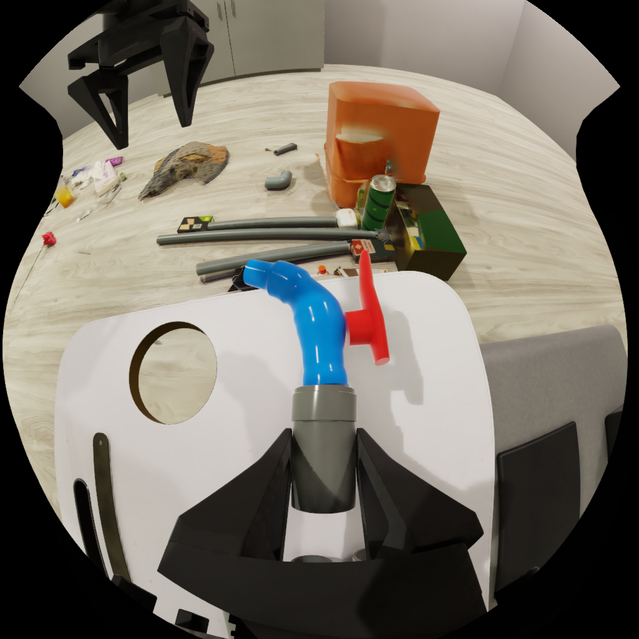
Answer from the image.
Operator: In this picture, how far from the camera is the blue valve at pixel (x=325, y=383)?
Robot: 11.8 centimeters
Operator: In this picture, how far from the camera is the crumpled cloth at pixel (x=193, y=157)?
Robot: 67.5 centimeters
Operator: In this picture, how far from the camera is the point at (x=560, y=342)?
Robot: 26.3 centimeters
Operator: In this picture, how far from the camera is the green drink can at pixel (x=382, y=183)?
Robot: 46.4 centimeters
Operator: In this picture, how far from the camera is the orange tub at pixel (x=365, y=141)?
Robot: 44.8 centimeters
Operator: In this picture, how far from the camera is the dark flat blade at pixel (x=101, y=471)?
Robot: 14.0 centimeters
